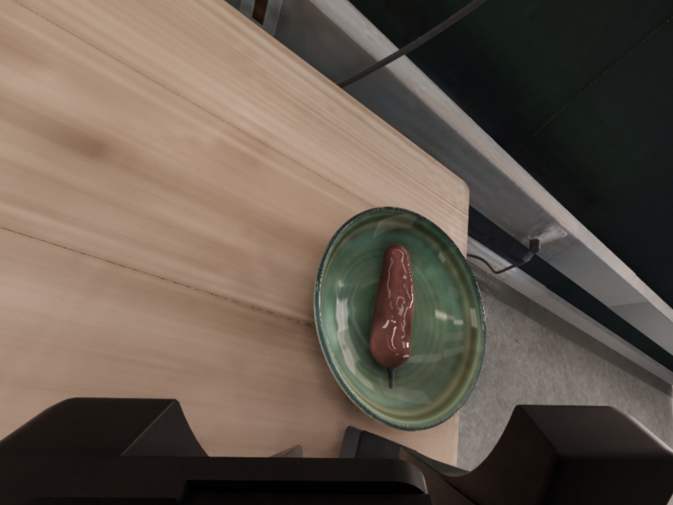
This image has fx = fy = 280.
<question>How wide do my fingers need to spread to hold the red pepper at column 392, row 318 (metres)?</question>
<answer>0.038 m</answer>
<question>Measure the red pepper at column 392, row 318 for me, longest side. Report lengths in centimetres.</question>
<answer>12.5 cm</answer>
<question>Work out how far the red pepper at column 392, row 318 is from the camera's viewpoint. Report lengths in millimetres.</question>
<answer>252 mm</answer>
